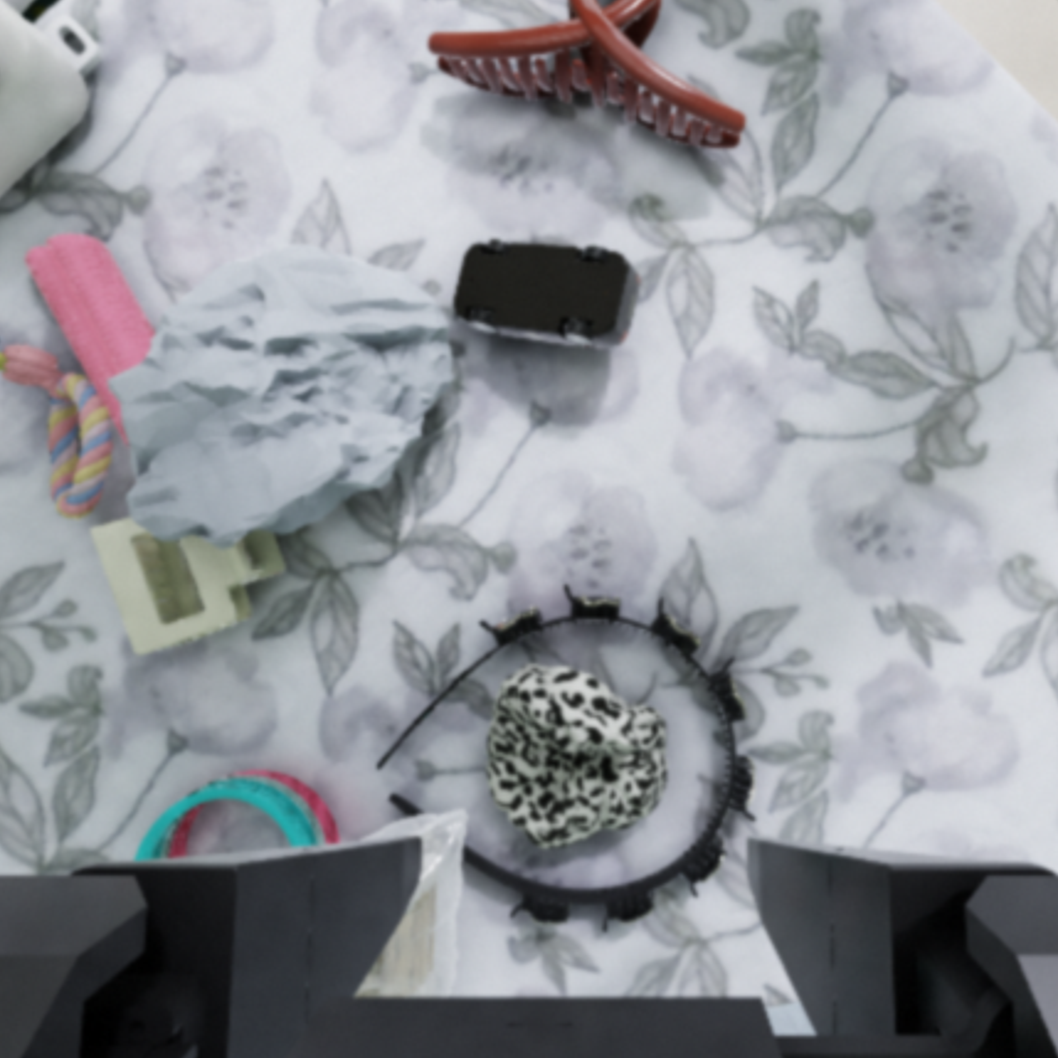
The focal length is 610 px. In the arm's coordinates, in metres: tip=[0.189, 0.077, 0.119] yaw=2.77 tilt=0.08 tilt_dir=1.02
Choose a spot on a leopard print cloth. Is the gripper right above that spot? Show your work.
Leopard print cloth: at (598, 753)
Where the gripper would land: (594, 761)
Offset right in the picture ~ 0.001 m
Offset up in the picture ~ 0.003 m
Picture right, in the arm's axes = (cos(yaw), sin(yaw)) = (cos(2.77), sin(2.77)) = (-0.932, 0.363)
Picture up, in the arm's axes = (-sin(yaw), cos(yaw)) = (-0.363, -0.932)
Move = offset right * picture right + offset up * picture up = 0.001 * (-0.932, 0.363) + 0.003 * (-0.363, -0.932) = (-0.002, -0.002) m
New position = tip + move = (0.189, 0.077) + (-0.002, -0.002) = (0.187, 0.075) m
Distance to move = sqrt((-0.002)**2 + (-0.002)**2) = 0.003 m
Lined up (within 0.02 m)? 0.003 < 0.02, so yes
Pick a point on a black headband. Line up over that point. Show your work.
Black headband: at (553, 898)
Where the gripper would land: (594, 761)
Offset right in the picture ~ -0.017 m
Offset up in the picture ~ -0.060 m
Picture right, in the arm's axes = (cos(yaw), sin(yaw)) = (cos(2.77), sin(2.77)) = (-0.932, 0.363)
Picture up, in the arm's axes = (-sin(yaw), cos(yaw)) = (-0.363, -0.932)
Move = offset right * picture right + offset up * picture up = -0.017 * (-0.932, 0.363) + (-0.060) * (-0.363, -0.932) = (0.038, 0.050) m
New position = tip + move = (0.189, 0.077) + (0.038, 0.050) = (0.227, 0.127) m
Distance to move = sqrt(0.038**2 + 0.050**2) = 0.063 m
Lined up to begin with (within 0.02 m)? 0.063 >= 0.02, so no
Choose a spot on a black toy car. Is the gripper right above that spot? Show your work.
Black toy car: at (590, 282)
Where the gripper would land: (594, 761)
Offset right in the picture ~ -0.003 m
Offset up in the picture ~ 0.172 m
Picture right, in the arm's axes = (cos(yaw), sin(yaw)) = (cos(2.77), sin(2.77)) = (-0.932, 0.363)
Picture up, in the arm's axes = (-sin(yaw), cos(yaw)) = (-0.363, -0.932)
Move = offset right * picture right + offset up * picture up = -0.003 * (-0.932, 0.363) + 0.172 * (-0.363, -0.932) = (-0.060, -0.161) m
New position = tip + move = (0.189, 0.077) + (-0.060, -0.161) = (0.129, -0.084) m
Distance to move = sqrt((-0.060)**2 + (-0.161)**2) = 0.172 m
Lined up (within 0.02 m)? 0.172 >= 0.02, so no
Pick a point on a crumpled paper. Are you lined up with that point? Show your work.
Crumpled paper: at (270, 390)
Where the gripper would land: (594, 761)
Offset right in the picture ~ -0.107 m
Offset up in the picture ~ 0.129 m
Picture right, in the arm's axes = (cos(yaw), sin(yaw)) = (cos(2.77), sin(2.77)) = (-0.932, 0.363)
Picture up, in the arm's axes = (-sin(yaw), cos(yaw)) = (-0.363, -0.932)
Move = offset right * picture right + offset up * picture up = -0.107 * (-0.932, 0.363) + 0.129 * (-0.363, -0.932) = (0.053, -0.159) m
New position = tip + move = (0.189, 0.077) + (0.053, -0.159) = (0.242, -0.082) m
Distance to move = sqrt(0.053**2 + (-0.159)**2) = 0.168 m
Lined up (within 0.02 m)? 0.168 >= 0.02, so no
